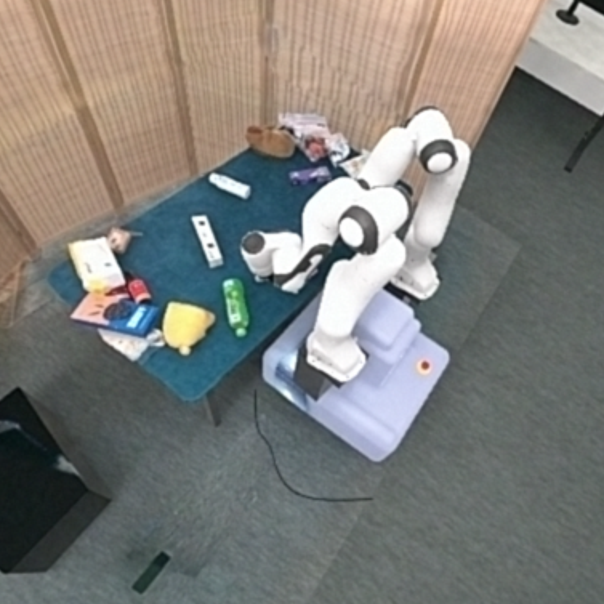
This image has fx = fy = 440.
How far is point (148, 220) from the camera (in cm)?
170.1
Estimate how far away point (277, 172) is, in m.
1.97
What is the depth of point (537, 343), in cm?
278.8
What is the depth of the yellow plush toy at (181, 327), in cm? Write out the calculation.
Physical span ≈ 15.9 cm
Edge pixels: (170, 345), (196, 306)
Apparent span = √((196 − 170)² + (345 − 306)²) = 47 px
Depth = focal length × physical span / apparent span = 440 × 15.9 / 47 = 148.9 cm
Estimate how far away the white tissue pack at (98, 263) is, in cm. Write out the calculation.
Physical span ≈ 19.2 cm
Edge pixels: (92, 240), (106, 292)
Apparent span = √((106 − 92)² + (292 − 240)²) = 54 px
Depth = focal length × physical span / apparent span = 440 × 19.2 / 54 = 156.4 cm
